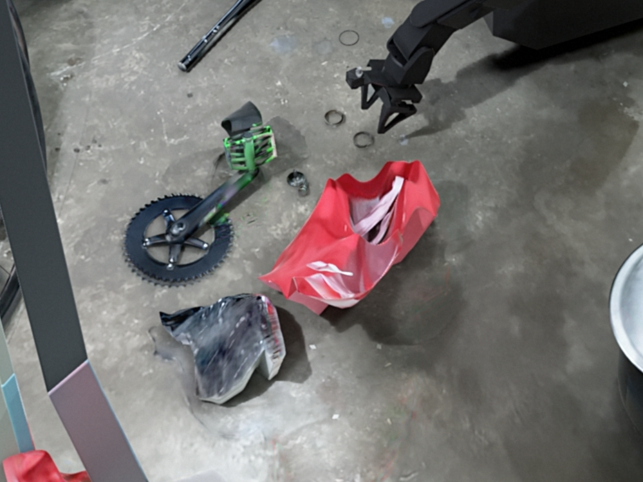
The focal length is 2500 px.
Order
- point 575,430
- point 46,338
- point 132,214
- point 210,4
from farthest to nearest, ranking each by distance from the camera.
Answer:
point 210,4
point 132,214
point 575,430
point 46,338

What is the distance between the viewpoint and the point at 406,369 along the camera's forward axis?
4.182 metres

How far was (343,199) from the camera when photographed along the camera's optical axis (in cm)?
424.2

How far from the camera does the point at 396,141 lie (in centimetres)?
447.3

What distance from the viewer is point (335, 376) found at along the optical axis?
418.1cm

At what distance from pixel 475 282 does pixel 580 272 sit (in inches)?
7.12

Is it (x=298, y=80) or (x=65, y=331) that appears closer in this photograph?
(x=65, y=331)

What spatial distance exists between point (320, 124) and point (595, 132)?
19.47 inches

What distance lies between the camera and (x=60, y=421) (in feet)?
13.634

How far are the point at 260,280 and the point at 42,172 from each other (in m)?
1.012

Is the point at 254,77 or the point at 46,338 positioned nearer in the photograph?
the point at 46,338

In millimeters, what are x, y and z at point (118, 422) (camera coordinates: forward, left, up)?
(3838, 313, -279)

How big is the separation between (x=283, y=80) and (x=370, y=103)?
7.93 inches

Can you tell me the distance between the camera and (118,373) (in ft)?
13.800

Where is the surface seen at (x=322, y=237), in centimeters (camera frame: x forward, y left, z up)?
(420.3, -0.1, 0.5)

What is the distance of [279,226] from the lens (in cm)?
437.4

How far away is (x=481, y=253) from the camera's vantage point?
4316 millimetres
